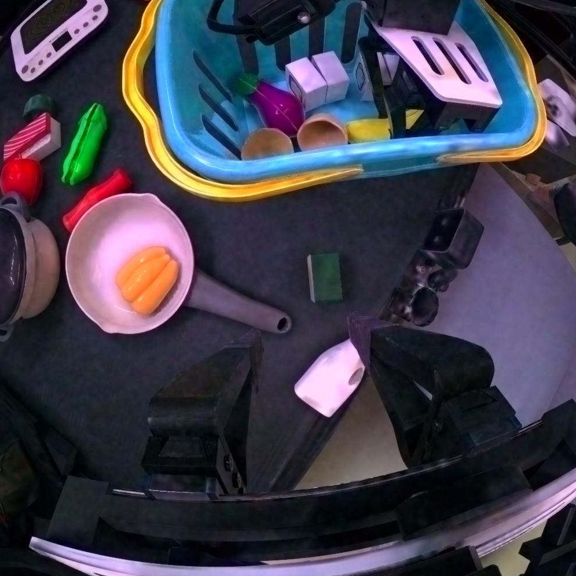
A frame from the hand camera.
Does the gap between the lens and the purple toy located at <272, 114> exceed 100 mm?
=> Yes
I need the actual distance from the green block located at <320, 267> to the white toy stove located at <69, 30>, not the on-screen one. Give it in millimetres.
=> Around 442 mm
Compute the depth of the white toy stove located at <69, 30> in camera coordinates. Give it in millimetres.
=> Around 222 mm
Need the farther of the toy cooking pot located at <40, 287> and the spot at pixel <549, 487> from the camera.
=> The toy cooking pot located at <40, 287>
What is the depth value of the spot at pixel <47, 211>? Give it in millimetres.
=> Around 260 mm
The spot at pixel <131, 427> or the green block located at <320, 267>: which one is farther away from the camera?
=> The spot at pixel <131, 427>
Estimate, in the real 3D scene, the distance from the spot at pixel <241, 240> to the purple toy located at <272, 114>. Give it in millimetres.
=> Around 111 mm
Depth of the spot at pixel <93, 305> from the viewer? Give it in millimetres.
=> Around 236 mm
